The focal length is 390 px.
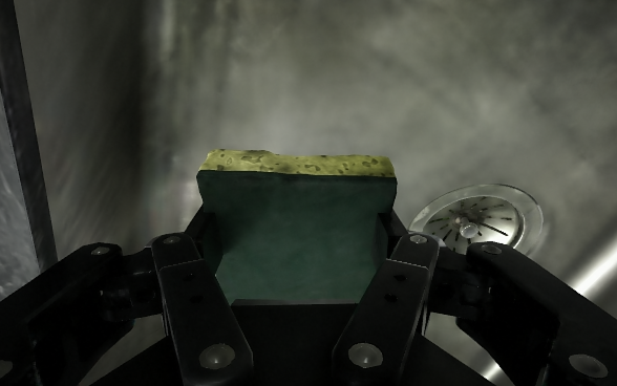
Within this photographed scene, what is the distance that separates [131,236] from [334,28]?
0.20 m

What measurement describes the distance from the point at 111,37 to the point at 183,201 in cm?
15.5

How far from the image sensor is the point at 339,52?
24.0 centimetres

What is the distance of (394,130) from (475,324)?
0.18 meters

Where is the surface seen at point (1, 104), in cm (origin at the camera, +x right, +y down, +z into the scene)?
(-8.6, -2.5, 10.6)

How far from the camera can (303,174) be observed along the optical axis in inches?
5.33

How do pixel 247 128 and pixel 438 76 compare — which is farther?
pixel 247 128

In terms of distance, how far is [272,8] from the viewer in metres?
0.22

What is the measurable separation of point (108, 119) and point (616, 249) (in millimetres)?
393

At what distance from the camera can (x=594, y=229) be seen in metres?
0.33

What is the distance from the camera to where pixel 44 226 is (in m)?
0.14

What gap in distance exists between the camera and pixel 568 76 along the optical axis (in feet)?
0.82

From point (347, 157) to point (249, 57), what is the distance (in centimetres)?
13.0

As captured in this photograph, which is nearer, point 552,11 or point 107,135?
point 107,135

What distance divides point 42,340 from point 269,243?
0.08 m

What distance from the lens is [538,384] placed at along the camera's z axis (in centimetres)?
7.8

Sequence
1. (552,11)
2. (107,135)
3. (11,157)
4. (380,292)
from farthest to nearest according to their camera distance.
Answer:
(552,11)
(107,135)
(11,157)
(380,292)

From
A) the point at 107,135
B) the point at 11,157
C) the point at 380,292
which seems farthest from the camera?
the point at 107,135

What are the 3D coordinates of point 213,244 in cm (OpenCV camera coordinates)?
(-3.5, 1.9, 14.0)

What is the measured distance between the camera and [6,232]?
13.6 centimetres

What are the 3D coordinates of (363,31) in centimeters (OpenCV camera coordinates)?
(3.3, -9.7, 23.2)

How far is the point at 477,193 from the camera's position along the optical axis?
1.027ft
